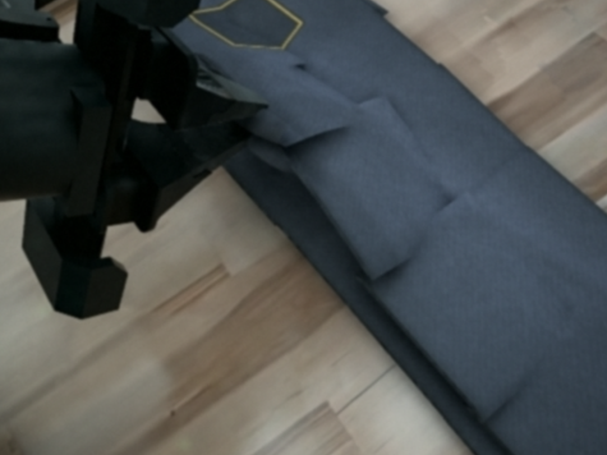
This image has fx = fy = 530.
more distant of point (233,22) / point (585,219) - Point (233,22)
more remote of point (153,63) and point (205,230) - Point (205,230)
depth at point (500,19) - 0.36m
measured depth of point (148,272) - 0.32m
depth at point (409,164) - 0.30m
